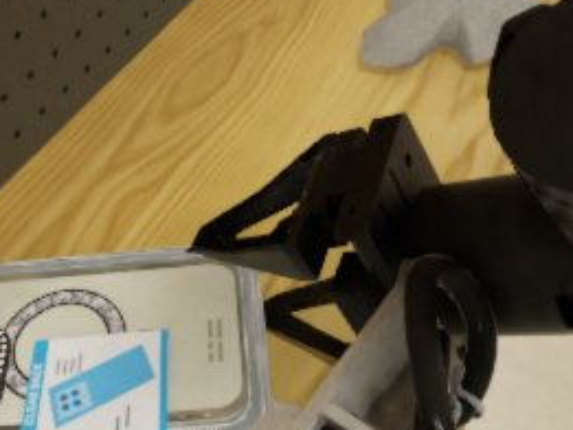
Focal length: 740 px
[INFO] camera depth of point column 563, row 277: 24 centimetres
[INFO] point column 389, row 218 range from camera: 26 centimetres
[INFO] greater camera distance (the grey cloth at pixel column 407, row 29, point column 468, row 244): the grey cloth at pixel column 407, row 29
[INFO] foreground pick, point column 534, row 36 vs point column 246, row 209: point column 534, row 36
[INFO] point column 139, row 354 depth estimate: 31 centimetres
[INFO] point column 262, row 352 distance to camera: 32 centimetres
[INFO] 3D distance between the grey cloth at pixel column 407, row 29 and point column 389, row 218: 27 centimetres
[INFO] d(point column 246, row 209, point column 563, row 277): 13 centimetres
